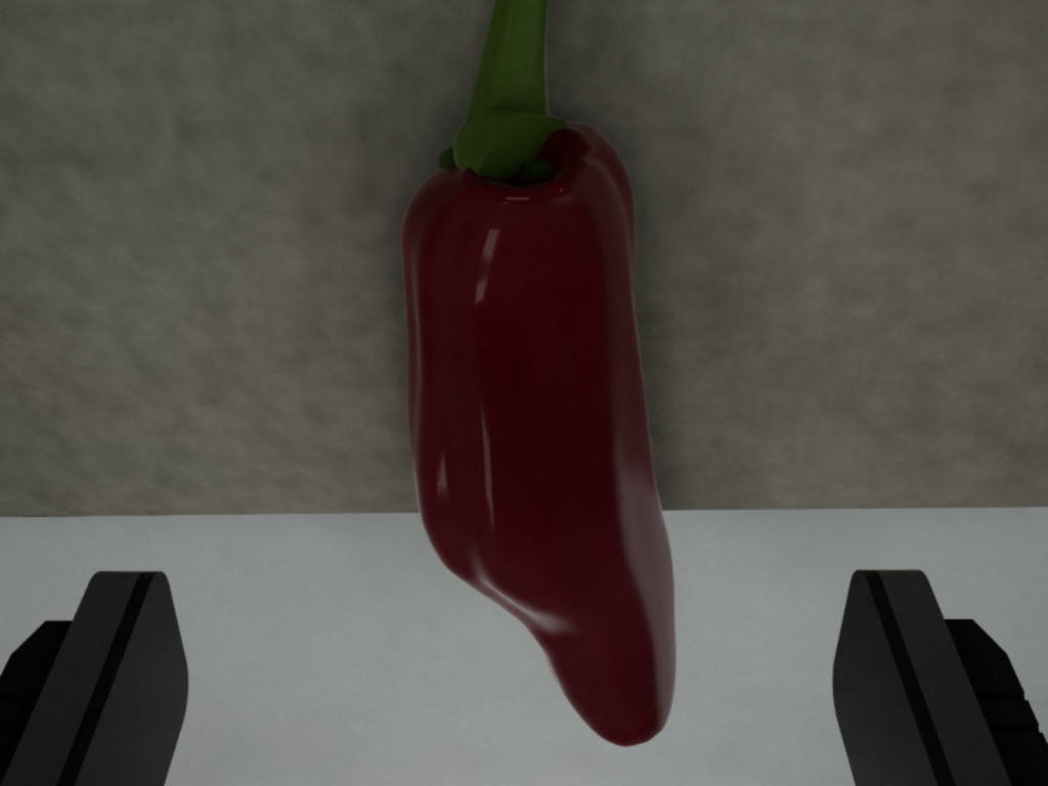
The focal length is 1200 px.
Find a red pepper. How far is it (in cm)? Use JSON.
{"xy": [529, 347], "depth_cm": 18.0}
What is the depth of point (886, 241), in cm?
21.1
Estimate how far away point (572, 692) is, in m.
0.243
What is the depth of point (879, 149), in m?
0.202
